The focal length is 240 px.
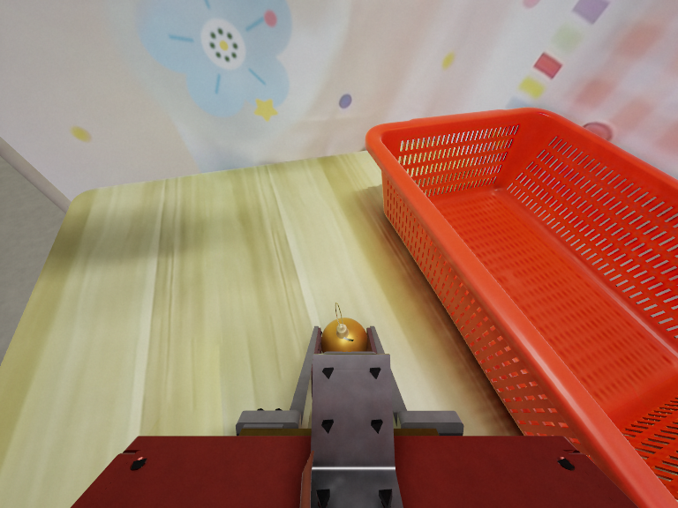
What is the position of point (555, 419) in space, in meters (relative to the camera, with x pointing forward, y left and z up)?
(0.146, -0.129, -0.099)

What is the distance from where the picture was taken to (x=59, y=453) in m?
0.171

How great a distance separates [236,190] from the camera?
349mm

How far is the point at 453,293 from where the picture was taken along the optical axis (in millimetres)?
215

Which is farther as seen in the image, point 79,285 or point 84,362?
point 79,285

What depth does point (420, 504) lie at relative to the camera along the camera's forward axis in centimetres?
7.1

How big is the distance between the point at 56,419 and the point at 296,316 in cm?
18.9

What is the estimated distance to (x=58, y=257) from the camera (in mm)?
265

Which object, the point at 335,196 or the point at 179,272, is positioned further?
the point at 335,196

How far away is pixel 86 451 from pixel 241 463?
18.4 cm

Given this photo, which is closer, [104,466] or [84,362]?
[104,466]

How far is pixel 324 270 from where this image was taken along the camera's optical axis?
0.902 feet

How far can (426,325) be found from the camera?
0.242m

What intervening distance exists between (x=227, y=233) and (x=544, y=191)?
16.23 inches

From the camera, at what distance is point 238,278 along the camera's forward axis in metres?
0.263

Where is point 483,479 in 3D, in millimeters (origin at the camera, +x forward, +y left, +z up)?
(77, -45, -71)

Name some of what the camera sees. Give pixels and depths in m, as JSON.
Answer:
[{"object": "red plastic basket", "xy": [561, 370], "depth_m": 0.121}]
